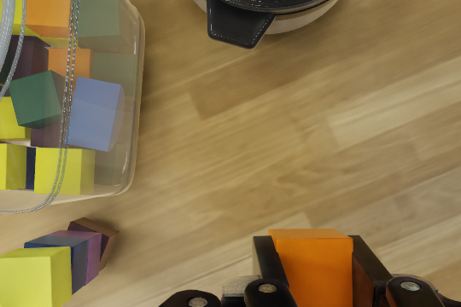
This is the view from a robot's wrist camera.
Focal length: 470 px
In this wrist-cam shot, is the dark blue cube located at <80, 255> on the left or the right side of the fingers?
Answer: Left
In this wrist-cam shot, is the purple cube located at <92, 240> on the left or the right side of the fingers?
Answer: Left
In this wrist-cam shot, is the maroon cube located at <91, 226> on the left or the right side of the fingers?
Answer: Left
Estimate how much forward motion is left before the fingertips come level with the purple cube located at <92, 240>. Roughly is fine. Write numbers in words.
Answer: Nine centimetres
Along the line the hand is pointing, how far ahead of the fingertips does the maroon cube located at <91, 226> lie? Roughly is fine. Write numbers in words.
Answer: Twelve centimetres
